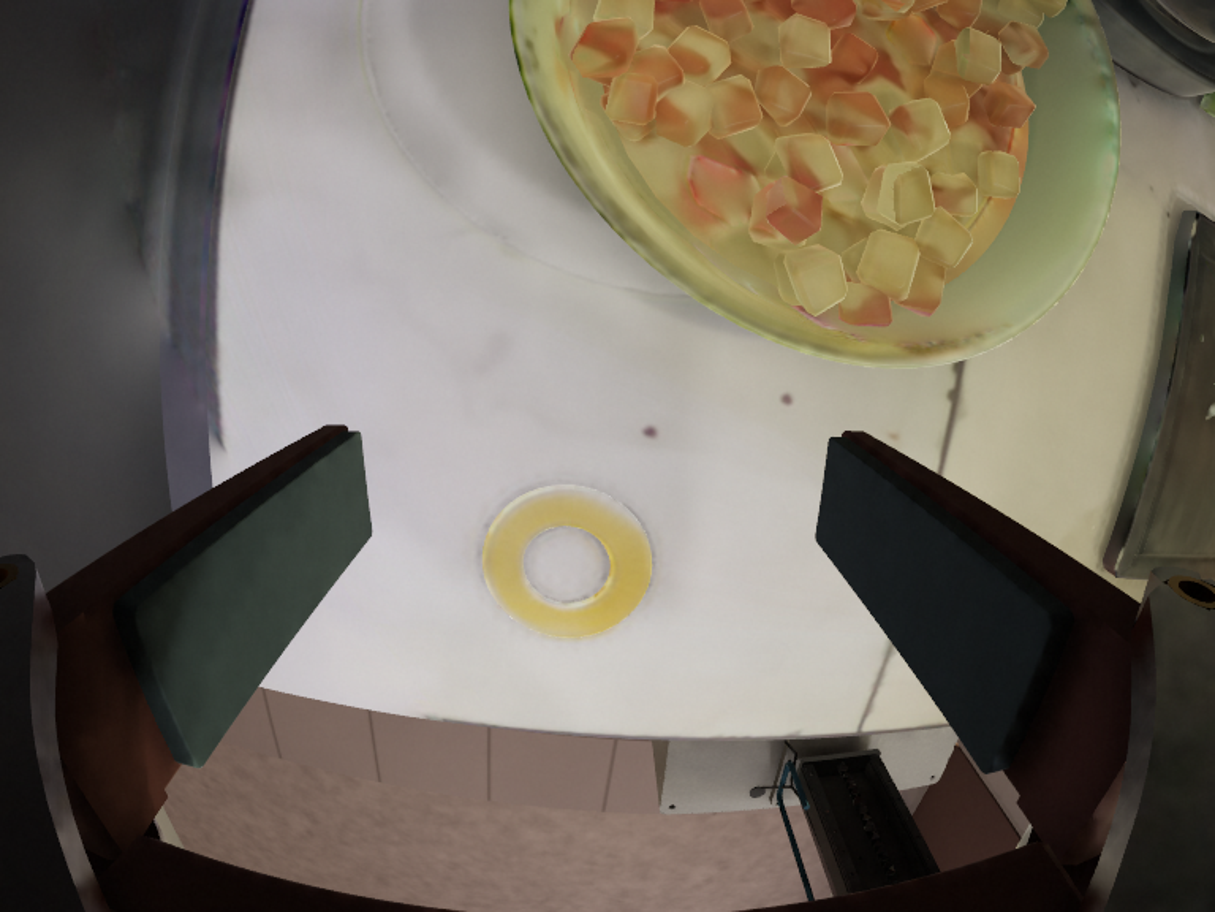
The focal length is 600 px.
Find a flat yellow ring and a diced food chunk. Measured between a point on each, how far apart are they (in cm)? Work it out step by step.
Flat yellow ring: at (500, 545), depth ≈ 23.8 cm
Diced food chunk: at (608, 56), depth ≈ 14.7 cm
Gap in the image plane ≈ 15.9 cm
Depth gap = 23.8 - 14.7 = 9.1 cm
Straight-line distance = sqrt(gap in the image plane^2 + depth gap^2) = sqrt(15.9^2 + 9.1^2) = 18.3 cm
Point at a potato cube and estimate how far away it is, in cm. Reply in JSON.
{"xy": [897, 198], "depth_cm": 15.9}
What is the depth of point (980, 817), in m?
1.073
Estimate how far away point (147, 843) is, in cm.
1.8
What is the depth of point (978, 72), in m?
0.148
